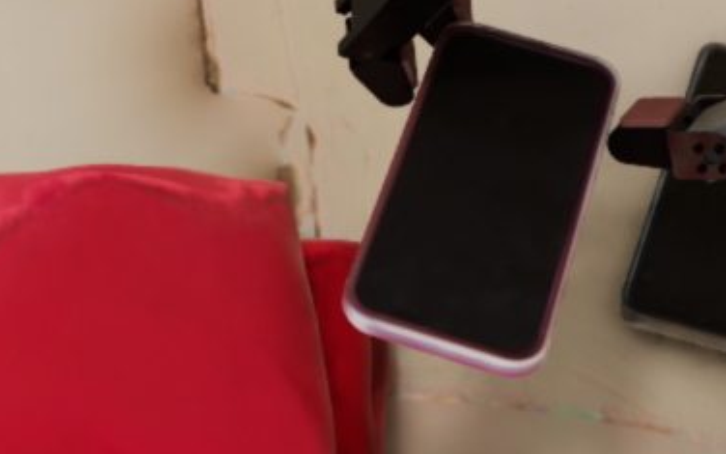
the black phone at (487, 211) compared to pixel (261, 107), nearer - The black phone at (487, 211)
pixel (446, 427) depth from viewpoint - 0.783 m
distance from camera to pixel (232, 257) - 0.649 m
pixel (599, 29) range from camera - 0.900 m
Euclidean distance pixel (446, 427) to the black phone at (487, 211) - 0.200 m
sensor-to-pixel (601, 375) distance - 0.791 m
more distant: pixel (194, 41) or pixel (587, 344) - Pixel (194, 41)
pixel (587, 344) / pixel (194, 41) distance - 0.289 m
